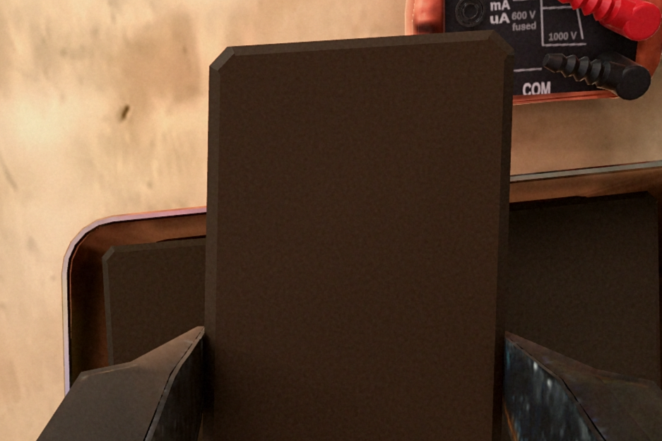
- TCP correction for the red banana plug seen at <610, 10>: 0.08 metres right / 0.05 metres up
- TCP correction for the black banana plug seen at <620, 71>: 0.09 metres right / 0.04 metres up
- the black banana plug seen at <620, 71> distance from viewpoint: 0.24 metres
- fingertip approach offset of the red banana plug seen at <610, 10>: 0.12 metres
